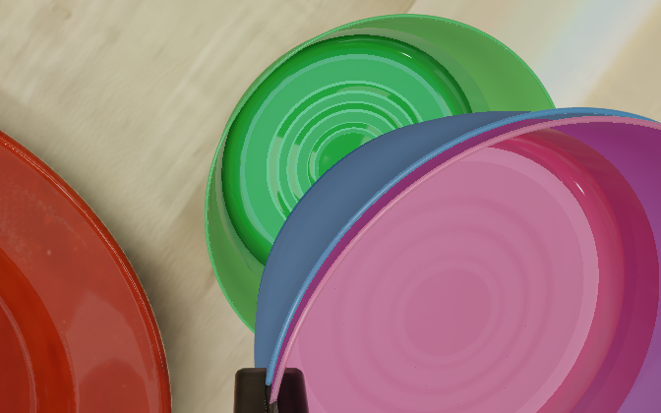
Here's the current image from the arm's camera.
Q1. i need the depth for the blue bowl at (339, 187)
Report lengths in cm.
A1. 17.9

Q2. Which has the larger distance to the camera, the point at (63, 369) or the point at (251, 374)?
A2. point at (63, 369)

Q3. How much distance separates the camera from the point at (239, 11)? Report lengths in cm.
A3. 28.7

Q4. Identify whichever of the point at (630, 2) and the point at (15, 37) lies farther from the camera.
A4. point at (630, 2)

Q5. Looking at this photo, what's the depth of the point at (175, 174)? Report lengths in cm.
A5. 30.0

Q6. So how far away from us is the point at (161, 67) in this picture? Report lengths in cm.
A6. 28.6

Q7. The point at (15, 37) to the blue bowl at (339, 187), how far? Report lengths in cm.
A7. 14.7

